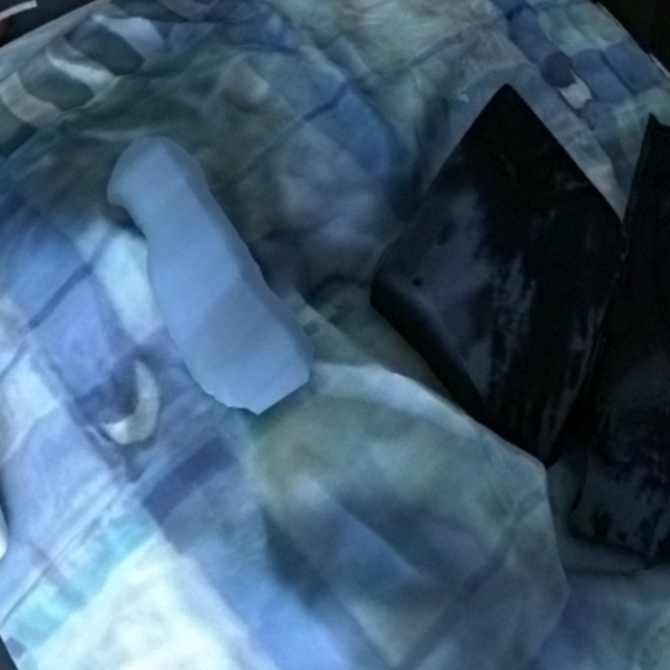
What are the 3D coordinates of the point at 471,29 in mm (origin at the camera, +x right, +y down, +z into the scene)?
(158, -337, 650)

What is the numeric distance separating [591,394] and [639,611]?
18.3 cm

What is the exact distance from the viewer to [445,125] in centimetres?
61.3

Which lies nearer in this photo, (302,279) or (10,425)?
(10,425)

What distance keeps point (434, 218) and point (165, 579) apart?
0.324m

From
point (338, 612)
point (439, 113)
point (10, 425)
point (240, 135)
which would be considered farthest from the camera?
point (439, 113)

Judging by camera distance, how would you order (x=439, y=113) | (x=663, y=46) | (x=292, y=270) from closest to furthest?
(x=292, y=270) < (x=439, y=113) < (x=663, y=46)

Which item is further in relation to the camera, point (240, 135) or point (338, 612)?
point (240, 135)

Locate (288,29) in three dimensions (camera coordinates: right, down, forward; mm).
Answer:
(-39, -314, 609)

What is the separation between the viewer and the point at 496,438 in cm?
43.5

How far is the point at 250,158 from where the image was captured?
54.7cm

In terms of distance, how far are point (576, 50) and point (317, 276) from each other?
466 mm

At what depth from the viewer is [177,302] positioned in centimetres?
43.1

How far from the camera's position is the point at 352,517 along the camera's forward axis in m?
0.385

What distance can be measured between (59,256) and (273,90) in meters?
0.271

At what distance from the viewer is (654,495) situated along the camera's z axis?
45.7 centimetres

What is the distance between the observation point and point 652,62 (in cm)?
72.8

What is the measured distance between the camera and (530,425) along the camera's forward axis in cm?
46.8

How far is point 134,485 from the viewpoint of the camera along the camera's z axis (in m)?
0.415

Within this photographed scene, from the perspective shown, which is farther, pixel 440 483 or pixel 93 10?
pixel 93 10

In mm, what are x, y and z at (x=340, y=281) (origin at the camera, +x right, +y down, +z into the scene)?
(5, -47, 564)

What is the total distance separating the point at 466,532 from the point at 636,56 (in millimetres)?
670

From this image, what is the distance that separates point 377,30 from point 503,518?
51.6cm
